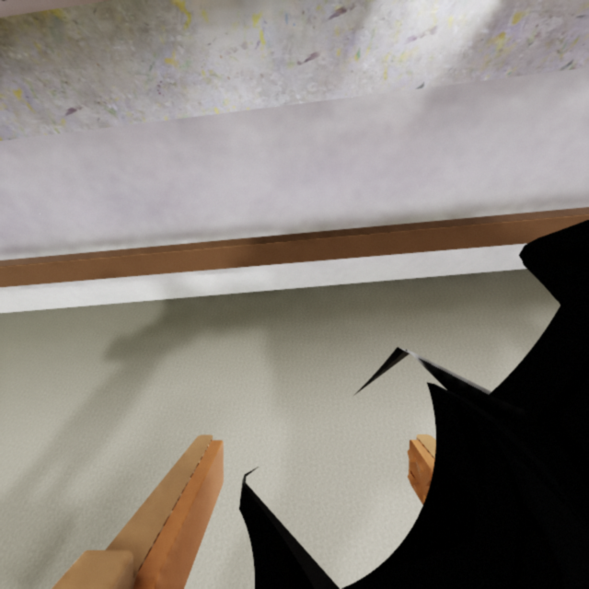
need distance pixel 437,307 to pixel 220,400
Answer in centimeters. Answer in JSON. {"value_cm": 70.2}
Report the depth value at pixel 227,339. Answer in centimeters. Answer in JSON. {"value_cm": 80.2}
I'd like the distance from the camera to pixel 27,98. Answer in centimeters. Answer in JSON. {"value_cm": 49.3}
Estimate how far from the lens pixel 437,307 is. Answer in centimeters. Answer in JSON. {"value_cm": 80.4}
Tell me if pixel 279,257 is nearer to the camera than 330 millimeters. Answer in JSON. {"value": false}
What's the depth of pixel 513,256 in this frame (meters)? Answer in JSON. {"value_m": 0.829}
